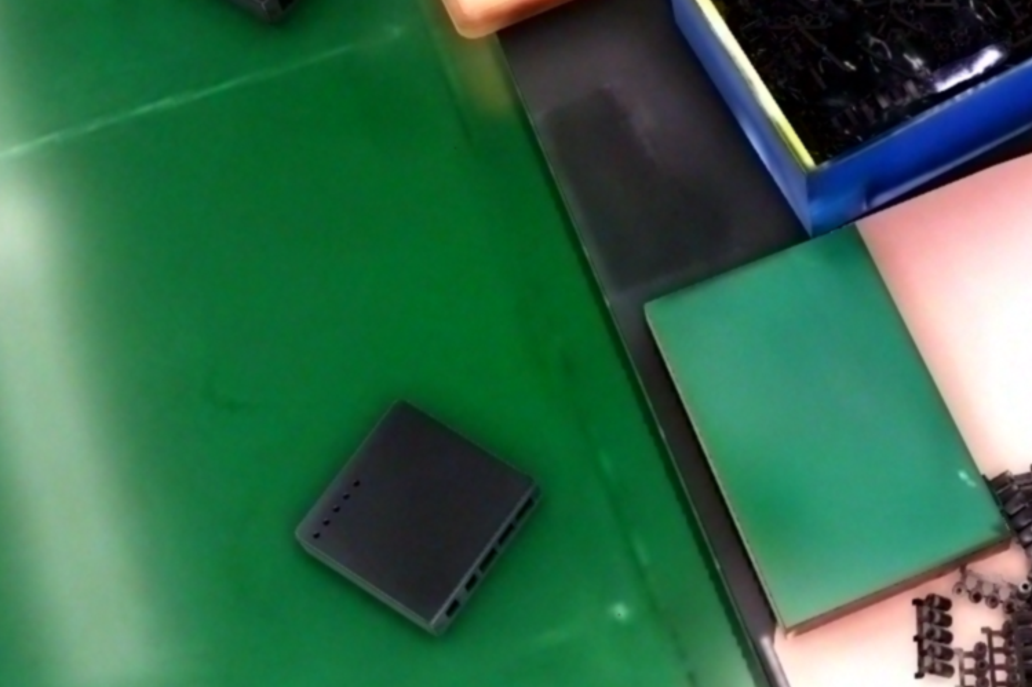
**Question:** How long is the green slab in actual size in cm?
**Answer:** 23.1 cm

**Question:** the green slab how wide
(in cm)
**Answer:** 14.5 cm

